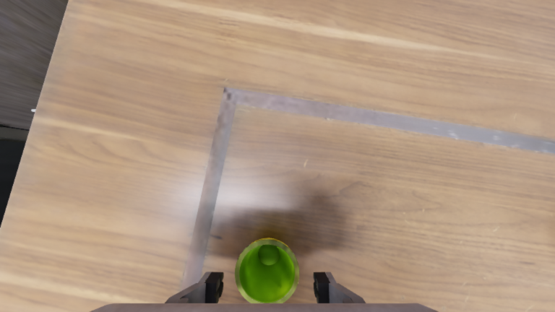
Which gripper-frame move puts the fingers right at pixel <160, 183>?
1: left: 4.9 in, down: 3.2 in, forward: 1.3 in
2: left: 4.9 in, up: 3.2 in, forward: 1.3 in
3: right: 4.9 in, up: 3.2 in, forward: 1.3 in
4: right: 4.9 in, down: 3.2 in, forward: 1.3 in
2: left: 4.9 in, up: 3.2 in, forward: 1.3 in
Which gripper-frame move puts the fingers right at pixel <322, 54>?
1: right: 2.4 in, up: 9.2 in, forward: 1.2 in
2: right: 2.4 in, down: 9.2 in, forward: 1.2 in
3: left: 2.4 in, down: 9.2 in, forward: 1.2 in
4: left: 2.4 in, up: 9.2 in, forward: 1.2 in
1: right: 2.4 in, up: 9.2 in, forward: 1.2 in
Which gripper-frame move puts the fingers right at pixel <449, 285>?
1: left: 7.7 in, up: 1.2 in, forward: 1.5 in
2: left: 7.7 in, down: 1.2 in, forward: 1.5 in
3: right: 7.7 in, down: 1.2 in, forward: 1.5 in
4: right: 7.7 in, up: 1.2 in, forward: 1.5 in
3: right: 7.7 in, down: 1.2 in, forward: 1.5 in
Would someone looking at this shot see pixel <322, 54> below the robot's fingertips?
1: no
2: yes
1: no
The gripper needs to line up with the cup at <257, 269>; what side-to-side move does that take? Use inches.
left: 0.5 in
